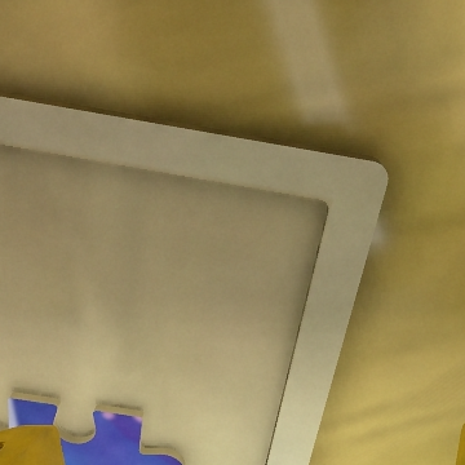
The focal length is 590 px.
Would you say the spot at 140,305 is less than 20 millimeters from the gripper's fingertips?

No.

